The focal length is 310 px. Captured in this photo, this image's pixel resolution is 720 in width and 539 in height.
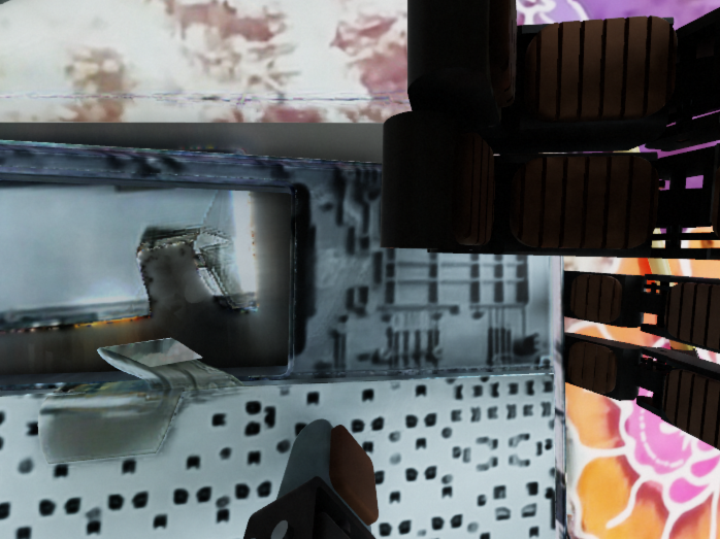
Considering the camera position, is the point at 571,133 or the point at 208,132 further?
the point at 208,132

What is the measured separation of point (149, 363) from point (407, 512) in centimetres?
10.4

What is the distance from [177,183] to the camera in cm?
11.6

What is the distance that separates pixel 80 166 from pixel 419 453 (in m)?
0.160

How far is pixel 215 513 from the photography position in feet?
0.355

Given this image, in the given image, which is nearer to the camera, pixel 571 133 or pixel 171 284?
pixel 571 133

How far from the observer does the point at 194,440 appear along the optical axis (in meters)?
0.108

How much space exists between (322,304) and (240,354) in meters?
0.039

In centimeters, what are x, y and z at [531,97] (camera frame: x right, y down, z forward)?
(3.2, -3.3, 5.6)

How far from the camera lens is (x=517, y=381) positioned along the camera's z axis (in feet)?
0.398

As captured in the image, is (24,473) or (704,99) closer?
(704,99)

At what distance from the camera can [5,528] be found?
10.2 centimetres

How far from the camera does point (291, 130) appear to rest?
0.417 feet

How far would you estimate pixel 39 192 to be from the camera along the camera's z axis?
11.7cm

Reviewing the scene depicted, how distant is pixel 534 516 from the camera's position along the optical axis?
0.398 feet

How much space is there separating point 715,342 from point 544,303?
5.1 cm

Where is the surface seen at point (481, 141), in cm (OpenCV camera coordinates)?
(1.9, -2.0, 4.8)

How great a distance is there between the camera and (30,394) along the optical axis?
0.338ft

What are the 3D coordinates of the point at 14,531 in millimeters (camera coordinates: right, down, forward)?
(-109, 83, 102)

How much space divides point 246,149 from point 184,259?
0.164ft

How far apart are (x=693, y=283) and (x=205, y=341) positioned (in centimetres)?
16.5
